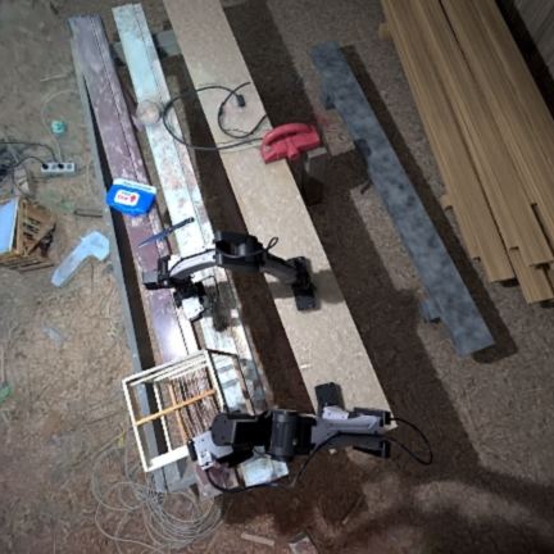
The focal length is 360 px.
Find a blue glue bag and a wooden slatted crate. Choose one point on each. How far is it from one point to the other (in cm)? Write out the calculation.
Blue glue bag: pixel (139, 194), depth ≈ 138.9 cm
Wooden slatted crate: pixel (26, 208), depth ≈ 180.3 cm
Offset in the image plane ≈ 75.6 cm
Depth offset = 180.3 - 138.9 = 41.4 cm
Total distance = √(offset in the image plane² + depth offset²) = √(75.6² + 41.4²) = 86.2 cm
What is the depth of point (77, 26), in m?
1.671
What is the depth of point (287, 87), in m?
2.258
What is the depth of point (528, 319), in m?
1.887
